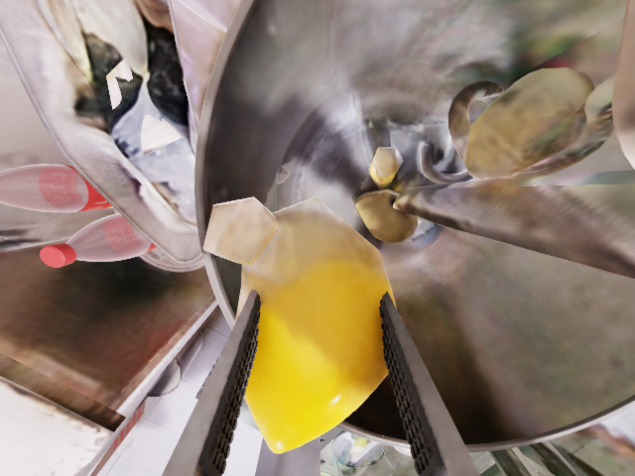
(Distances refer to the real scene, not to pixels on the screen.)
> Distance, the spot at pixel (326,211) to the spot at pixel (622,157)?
Approx. 37.8 cm.
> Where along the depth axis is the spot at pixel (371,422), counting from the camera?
Approx. 21.5 cm.
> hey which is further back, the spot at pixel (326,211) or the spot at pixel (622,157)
The spot at pixel (622,157).
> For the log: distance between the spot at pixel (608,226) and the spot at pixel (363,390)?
Approx. 14.9 cm.
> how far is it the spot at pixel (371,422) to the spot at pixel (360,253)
Approx. 20.7 cm.
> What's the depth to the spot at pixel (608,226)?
Approx. 10.3 cm.
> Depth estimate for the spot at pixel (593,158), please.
Approx. 26.7 cm.
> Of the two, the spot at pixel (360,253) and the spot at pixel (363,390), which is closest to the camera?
The spot at pixel (363,390).
